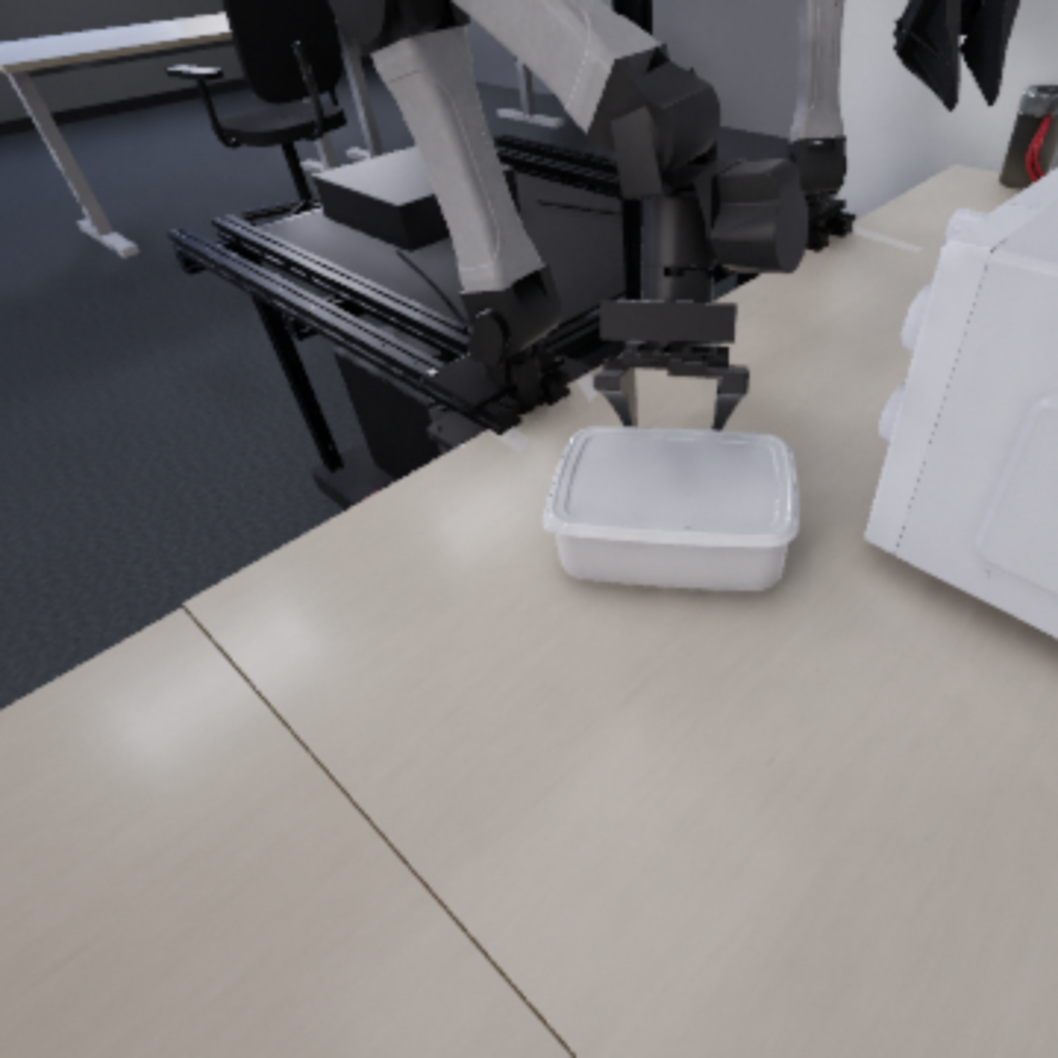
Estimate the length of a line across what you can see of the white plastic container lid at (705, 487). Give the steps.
Actual size: about 19.0 cm
Edges: (553, 481), (798, 491)
Size in the image = sqrt((798 - 553)^2 + (491 - 481)^2) = 245 px
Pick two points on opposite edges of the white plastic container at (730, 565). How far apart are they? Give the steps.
Actual size: about 16.9 cm
Edges: (561, 559), (781, 568)
Size in the image = sqrt((781 - 561)^2 + (568 - 559)^2) = 220 px
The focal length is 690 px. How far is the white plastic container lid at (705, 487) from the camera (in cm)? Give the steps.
Distance from the camera = focal length * actual size / size in the image = 690 * 19.0 / 245 = 53.5 cm
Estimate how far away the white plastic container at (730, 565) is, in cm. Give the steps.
Distance from the camera = focal length * actual size / size in the image = 690 * 16.9 / 220 = 53.0 cm
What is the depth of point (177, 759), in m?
0.452
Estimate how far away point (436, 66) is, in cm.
54.2
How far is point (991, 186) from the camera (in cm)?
120.7
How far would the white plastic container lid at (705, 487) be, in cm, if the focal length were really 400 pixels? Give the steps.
Distance from the camera = focal length * actual size / size in the image = 400 * 19.0 / 245 = 31.0 cm
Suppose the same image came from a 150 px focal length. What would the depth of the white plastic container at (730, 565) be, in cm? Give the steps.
Distance from the camera = focal length * actual size / size in the image = 150 * 16.9 / 220 = 11.5 cm
